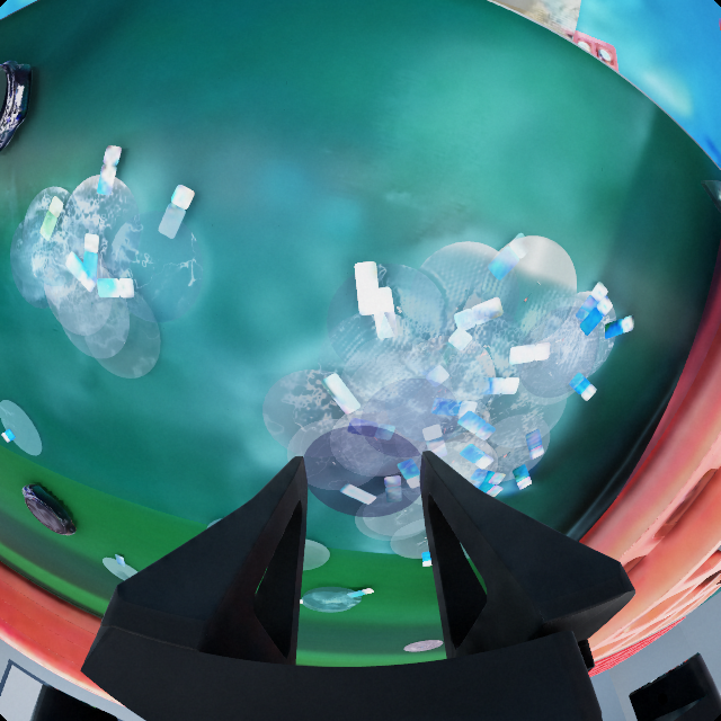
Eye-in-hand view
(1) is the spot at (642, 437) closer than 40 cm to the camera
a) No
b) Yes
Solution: b)
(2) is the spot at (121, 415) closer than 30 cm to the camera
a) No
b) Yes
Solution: b)
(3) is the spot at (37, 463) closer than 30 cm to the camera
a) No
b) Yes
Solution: b)
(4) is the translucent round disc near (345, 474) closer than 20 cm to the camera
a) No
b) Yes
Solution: b)
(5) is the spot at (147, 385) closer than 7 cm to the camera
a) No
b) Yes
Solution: a)
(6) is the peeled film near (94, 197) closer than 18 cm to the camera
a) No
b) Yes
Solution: b)
